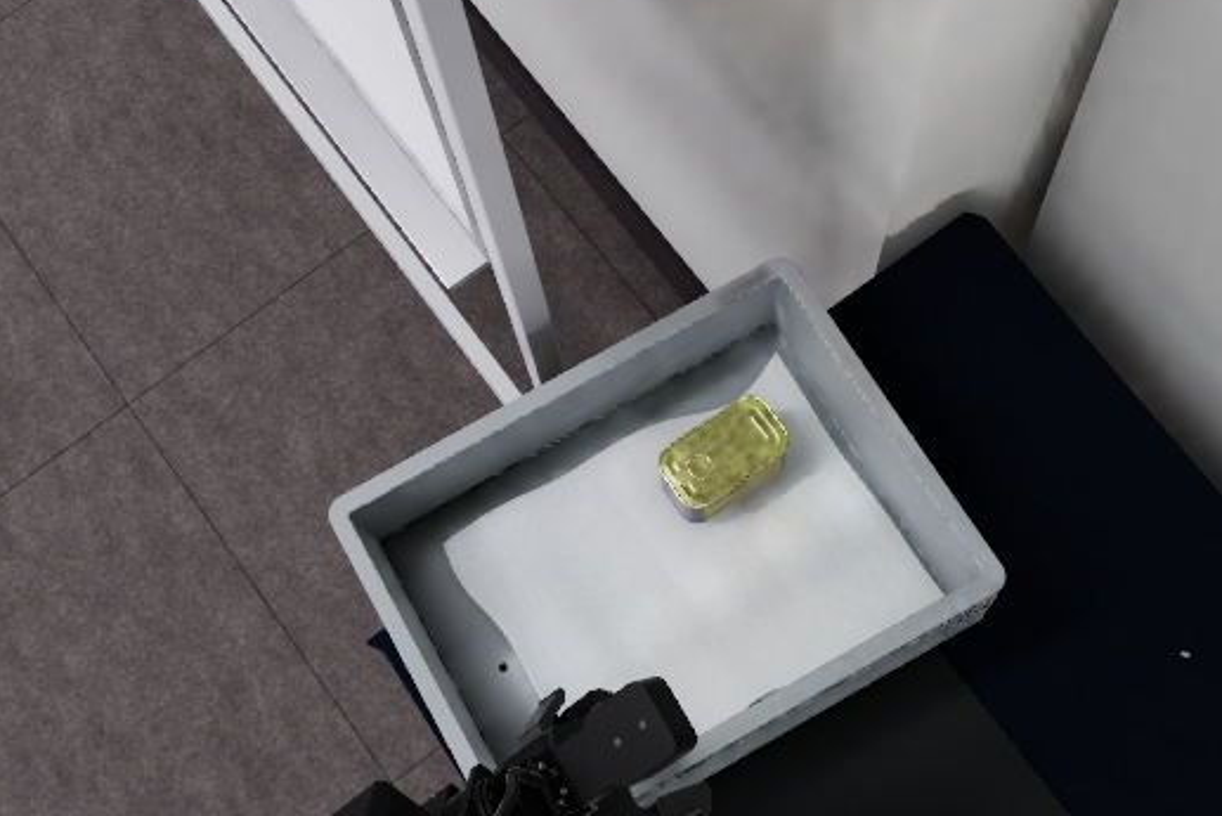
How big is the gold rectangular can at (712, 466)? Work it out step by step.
Real size ≈ 10.6 cm
Edge pixels: (666, 496), (782, 421)
Apparent size = √((782 − 666)² + (496 − 421)²) = 138 px
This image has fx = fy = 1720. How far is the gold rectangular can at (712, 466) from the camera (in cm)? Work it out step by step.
Distance = focal length × real size ÷ apparent size = 1720 × 10.6 ÷ 138 = 132.1 cm
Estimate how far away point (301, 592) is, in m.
2.113
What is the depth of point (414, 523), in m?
1.368
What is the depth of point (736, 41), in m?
1.457
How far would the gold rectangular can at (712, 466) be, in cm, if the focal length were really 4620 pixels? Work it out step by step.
Distance = focal length × real size ÷ apparent size = 4620 × 10.6 ÷ 138 = 354.9 cm
